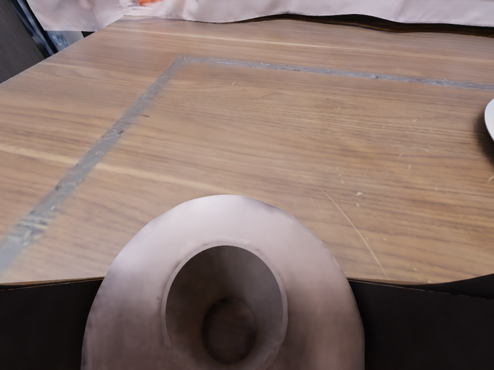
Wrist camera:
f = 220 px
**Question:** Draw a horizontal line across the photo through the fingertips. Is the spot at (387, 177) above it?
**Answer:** Yes

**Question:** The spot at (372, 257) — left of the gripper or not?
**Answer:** No

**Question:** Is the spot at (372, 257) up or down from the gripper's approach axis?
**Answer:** down

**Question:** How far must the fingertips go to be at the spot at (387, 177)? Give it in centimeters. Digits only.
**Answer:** 17.7

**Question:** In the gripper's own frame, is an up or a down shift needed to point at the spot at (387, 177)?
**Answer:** up

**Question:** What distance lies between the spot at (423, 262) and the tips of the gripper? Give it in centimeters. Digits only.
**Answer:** 14.2

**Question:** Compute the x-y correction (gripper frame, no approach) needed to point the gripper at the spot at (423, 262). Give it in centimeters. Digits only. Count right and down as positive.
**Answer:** (13.5, 2.2)

